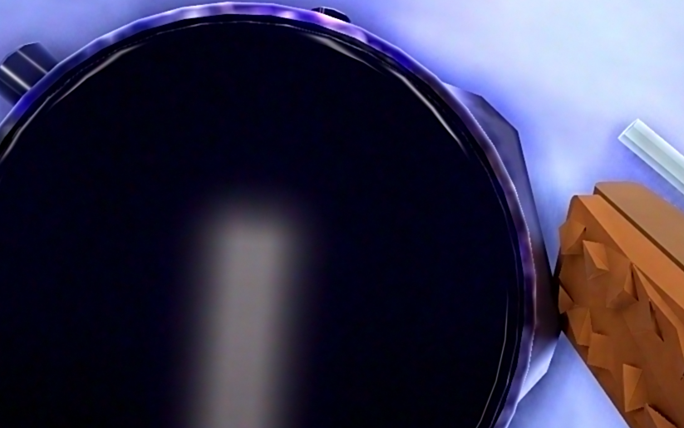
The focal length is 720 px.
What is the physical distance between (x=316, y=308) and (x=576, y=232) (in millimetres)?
24

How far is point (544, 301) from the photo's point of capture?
64 millimetres

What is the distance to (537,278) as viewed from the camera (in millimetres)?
63

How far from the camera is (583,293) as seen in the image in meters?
0.063

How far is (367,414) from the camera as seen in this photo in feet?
0.184

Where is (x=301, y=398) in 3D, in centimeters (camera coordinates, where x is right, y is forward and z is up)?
(-0.3, 5.5, -1.4)

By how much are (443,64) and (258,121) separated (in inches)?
1.03

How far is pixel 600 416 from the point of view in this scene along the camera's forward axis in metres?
0.074

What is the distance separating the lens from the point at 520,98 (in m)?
0.076

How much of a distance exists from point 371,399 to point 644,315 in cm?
2.0

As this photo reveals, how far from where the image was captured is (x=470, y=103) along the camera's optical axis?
0.065 metres

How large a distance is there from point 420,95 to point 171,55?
0.020 meters

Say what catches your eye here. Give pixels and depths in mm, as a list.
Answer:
- round black disc [302, 223]: 57 mm

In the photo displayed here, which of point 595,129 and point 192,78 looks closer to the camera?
point 192,78

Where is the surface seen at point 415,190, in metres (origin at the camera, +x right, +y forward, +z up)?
(0.006, 0.058, 0.002)

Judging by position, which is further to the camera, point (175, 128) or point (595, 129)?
point (595, 129)

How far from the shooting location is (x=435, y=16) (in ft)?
0.248
